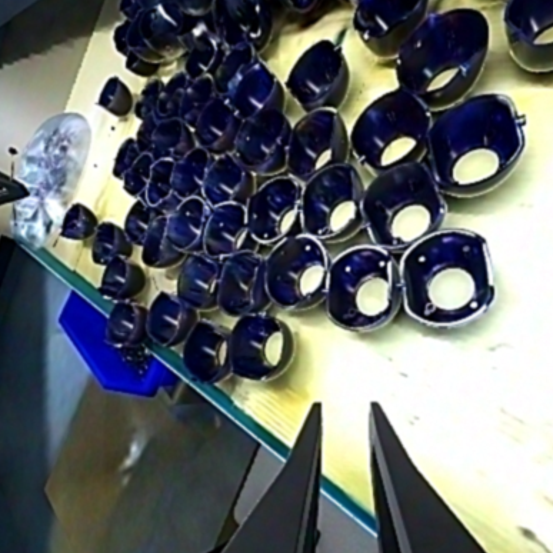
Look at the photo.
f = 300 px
(1) Could you estimate how far the surface at (x=240, y=97) is from the camera? Round it. Answer in a sentence.
Solution: As far as I can tell, the surface at (x=240, y=97) is 0.41 metres from the camera.
(2) Could you estimate how far the surface at (x=535, y=435) is from the camera? Round it. Answer in a sentence.
Solution: As far as I can tell, the surface at (x=535, y=435) is 0.14 metres from the camera.
(3) Could you estimate how far the dark blue shell at (x=153, y=252) is from the camera? Round it. Answer in a sentence.
Solution: As far as I can tell, the dark blue shell at (x=153, y=252) is 0.45 metres from the camera.
